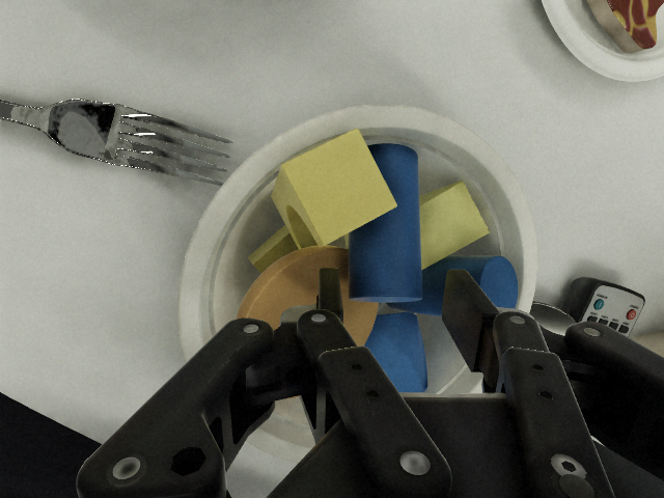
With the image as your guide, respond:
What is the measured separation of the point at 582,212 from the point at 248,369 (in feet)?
0.811

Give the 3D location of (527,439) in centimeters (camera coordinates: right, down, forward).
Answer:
(3.5, 3.4, 7.7)

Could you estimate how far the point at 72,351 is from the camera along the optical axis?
20.2 centimetres

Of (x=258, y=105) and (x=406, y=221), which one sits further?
(x=258, y=105)

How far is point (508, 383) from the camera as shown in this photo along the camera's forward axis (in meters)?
0.095

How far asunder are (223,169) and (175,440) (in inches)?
4.83

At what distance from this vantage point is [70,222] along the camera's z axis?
188mm

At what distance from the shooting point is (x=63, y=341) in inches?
7.88

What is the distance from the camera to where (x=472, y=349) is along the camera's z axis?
13.9 centimetres

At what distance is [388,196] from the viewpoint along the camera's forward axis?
0.146 metres

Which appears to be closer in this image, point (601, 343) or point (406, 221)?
point (601, 343)

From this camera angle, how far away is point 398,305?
0.719 feet

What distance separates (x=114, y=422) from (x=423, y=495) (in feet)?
0.667

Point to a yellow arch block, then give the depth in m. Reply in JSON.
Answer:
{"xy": [344, 198], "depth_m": 0.143}

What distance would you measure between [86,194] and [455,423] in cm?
17.5

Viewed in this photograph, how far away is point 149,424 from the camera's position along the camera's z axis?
82mm

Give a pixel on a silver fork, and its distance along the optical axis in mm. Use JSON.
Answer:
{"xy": [92, 140], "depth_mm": 178}

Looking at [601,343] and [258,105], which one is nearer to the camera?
[601,343]

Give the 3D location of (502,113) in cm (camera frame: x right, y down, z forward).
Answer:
(9.4, -7.4, 23.7)
